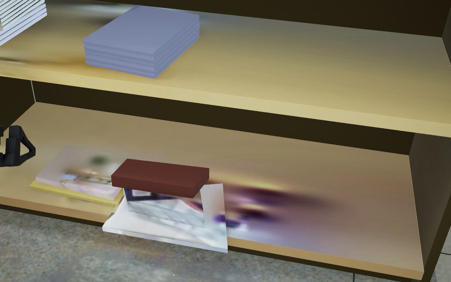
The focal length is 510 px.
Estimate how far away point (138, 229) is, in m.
1.003
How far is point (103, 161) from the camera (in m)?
1.173
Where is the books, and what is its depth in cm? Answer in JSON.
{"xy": [67, 164], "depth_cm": 115.8}
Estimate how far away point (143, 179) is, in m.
1.049
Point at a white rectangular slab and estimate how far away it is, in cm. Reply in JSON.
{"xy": [167, 232], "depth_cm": 99.9}
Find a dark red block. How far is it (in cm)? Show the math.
Location: (136, 174)
Opposite edges: (113, 173), (204, 183)
Apparent span = √((204 - 113)² + (183 - 173)²) = 92 px
Real span ≈ 18.9 cm
Depth = focal length · real span / apparent span = 510 · 18.9 / 92 = 104.8 cm
